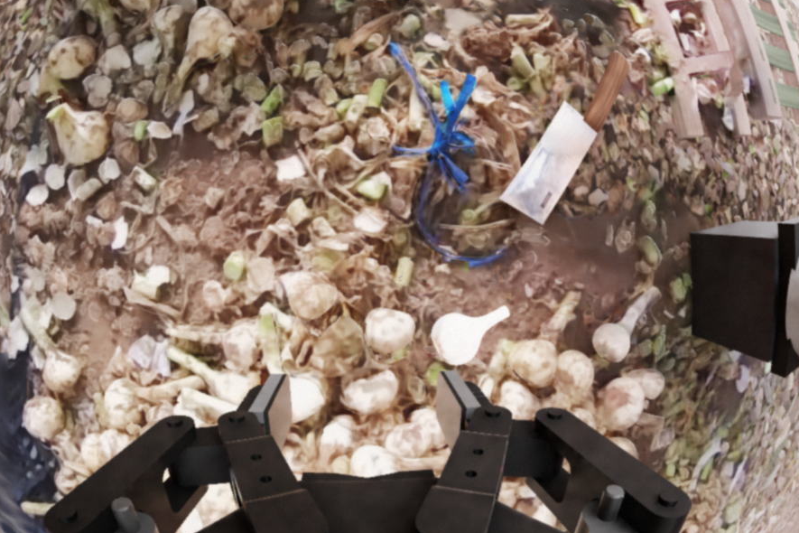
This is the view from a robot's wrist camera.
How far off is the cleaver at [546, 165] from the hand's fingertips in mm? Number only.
294

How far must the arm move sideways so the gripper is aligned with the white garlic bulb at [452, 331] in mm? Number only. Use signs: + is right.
+79

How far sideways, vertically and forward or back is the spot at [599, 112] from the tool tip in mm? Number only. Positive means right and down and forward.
[+241, -189, +189]

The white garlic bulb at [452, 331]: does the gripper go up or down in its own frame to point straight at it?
down

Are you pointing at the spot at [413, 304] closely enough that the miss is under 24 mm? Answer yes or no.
no

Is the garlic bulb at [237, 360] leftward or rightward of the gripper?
left

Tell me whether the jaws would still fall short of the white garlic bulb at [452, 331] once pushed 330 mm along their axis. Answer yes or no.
no

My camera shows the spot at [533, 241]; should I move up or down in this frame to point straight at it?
up

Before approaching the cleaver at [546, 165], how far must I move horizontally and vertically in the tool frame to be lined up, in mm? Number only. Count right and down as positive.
[+177, -129]

